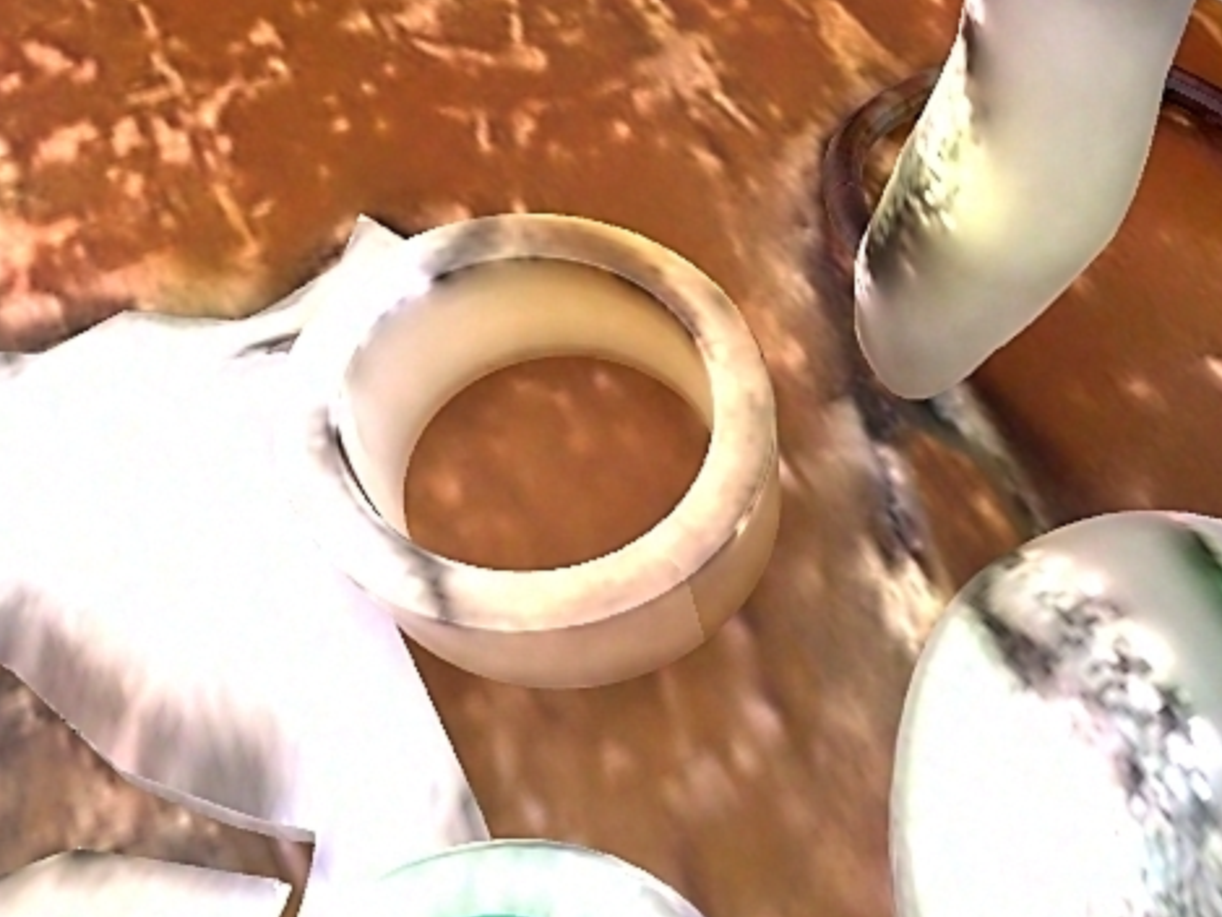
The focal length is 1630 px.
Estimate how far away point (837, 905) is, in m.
0.253
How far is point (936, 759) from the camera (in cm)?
22.7
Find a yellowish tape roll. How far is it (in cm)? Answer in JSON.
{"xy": [665, 306], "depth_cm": 27.4}
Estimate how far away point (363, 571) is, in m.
0.240
